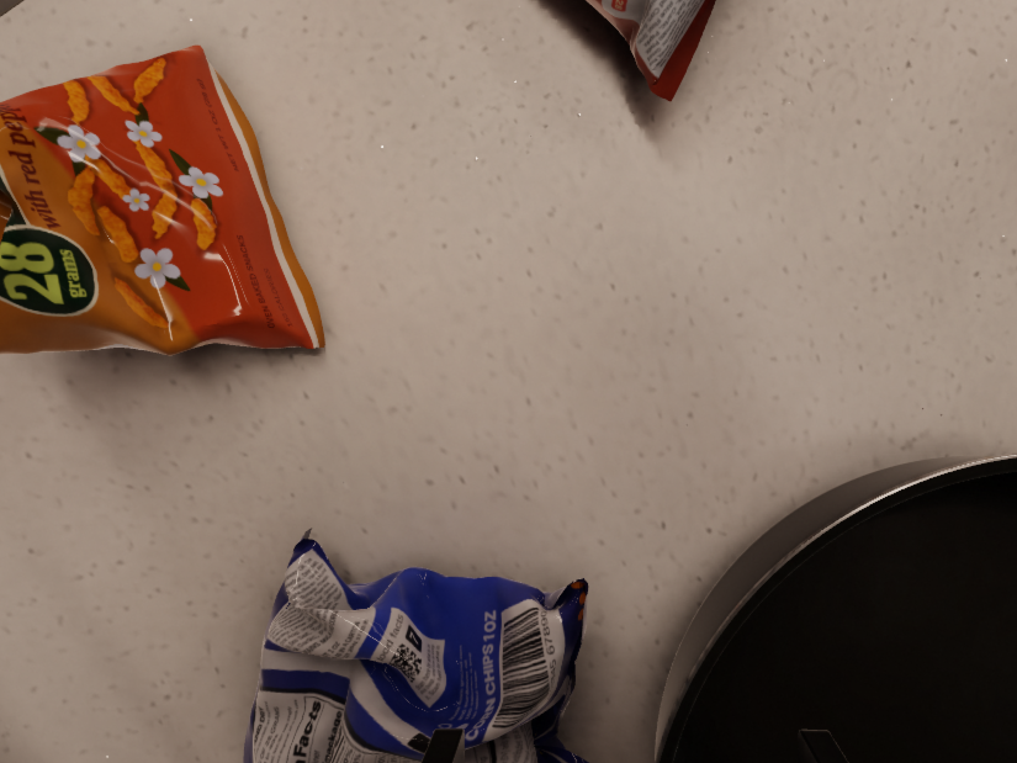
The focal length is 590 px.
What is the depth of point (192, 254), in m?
0.211
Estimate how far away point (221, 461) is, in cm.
25.2
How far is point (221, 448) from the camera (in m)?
0.252
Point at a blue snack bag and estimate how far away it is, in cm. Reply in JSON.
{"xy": [347, 740], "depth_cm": 20.5}
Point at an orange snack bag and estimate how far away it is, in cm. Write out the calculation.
Position in the image: (153, 167)
Opposite edges: (125, 64), (139, 350)
Size in pixels = sqrt((139 - 125)^2 + (350 - 64)^2) = 286 px
Physical size ≈ 10.0 cm
Depth = focal length * physical size / size in pixels = 590 * 10.0 / 286 = 20.6 cm
